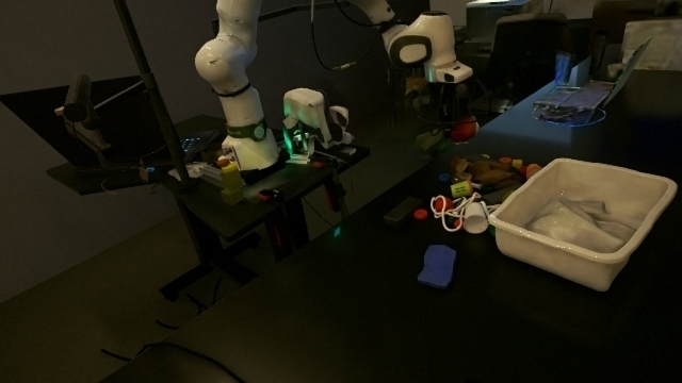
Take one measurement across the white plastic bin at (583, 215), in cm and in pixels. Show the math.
True size ≈ 27.3 cm
Endpoints: (516, 189), (644, 239)
Size in pixels = √((644 − 516)² + (239 − 189)²) = 137 px
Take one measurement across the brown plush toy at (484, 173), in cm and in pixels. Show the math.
True size ≈ 20.5 cm
Endpoints: (450, 169), (521, 178)
Size in pixels = √((521 − 450)² + (178 − 169)²) = 72 px
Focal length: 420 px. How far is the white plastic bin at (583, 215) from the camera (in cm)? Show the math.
Depth = focal length × true size / size in pixels = 420 × 27.3 / 137 = 83.7 cm
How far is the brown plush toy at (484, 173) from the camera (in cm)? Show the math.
Depth = focal length × true size / size in pixels = 420 × 20.5 / 72 = 119.6 cm
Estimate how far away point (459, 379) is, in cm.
71.7
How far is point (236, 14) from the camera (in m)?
1.082
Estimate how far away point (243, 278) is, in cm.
194.6
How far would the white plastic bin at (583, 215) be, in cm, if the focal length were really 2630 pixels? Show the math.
Depth = focal length × true size / size in pixels = 2630 × 27.3 / 137 = 524.1 cm
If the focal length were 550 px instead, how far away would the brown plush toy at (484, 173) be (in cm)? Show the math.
Depth = focal length × true size / size in pixels = 550 × 20.5 / 72 = 156.6 cm
